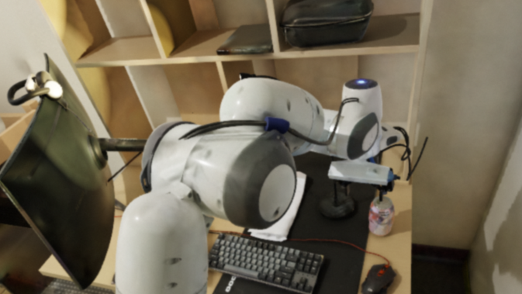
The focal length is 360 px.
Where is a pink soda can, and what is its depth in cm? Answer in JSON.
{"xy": [382, 213], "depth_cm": 102.9}
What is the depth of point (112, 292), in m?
2.11
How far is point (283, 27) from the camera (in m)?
1.00
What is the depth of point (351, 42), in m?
1.00
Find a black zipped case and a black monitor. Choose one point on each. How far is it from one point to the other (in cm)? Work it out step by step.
Black zipped case: at (330, 18), depth ~ 94.7 cm
Black monitor: at (72, 178), depth ~ 93.2 cm
Offset across the image ~ 80.1 cm
Depth offset = 94.7 - 93.2 = 1.5 cm
Total distance = sqrt(offset across the image**2 + depth offset**2) = sqrt(80.1**2 + 1.5**2) = 80.1 cm
